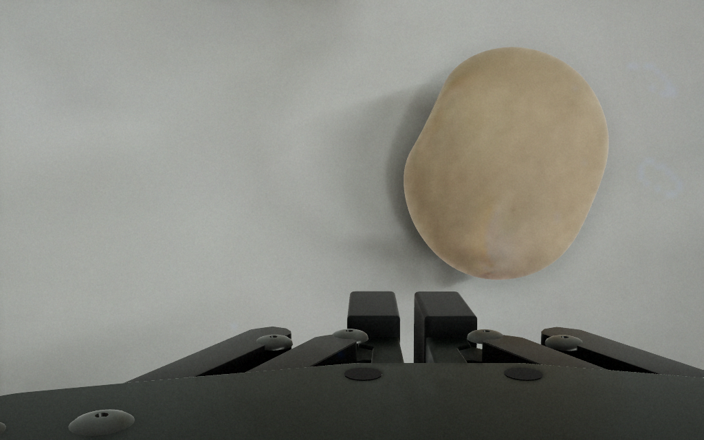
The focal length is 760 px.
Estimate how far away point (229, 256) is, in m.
0.217
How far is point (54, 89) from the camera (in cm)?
22.3
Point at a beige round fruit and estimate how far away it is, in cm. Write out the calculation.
Position in the image: (544, 133)
Edges: (456, 269), (559, 59)
Size in pixels = sqrt((559 - 456)**2 + (269 - 59)**2) = 234 px
Real size ~ 5.9 cm
Distance = focal length * real size / size in pixels = 760 * 5.9 / 234 = 19.2 cm
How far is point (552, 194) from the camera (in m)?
0.182
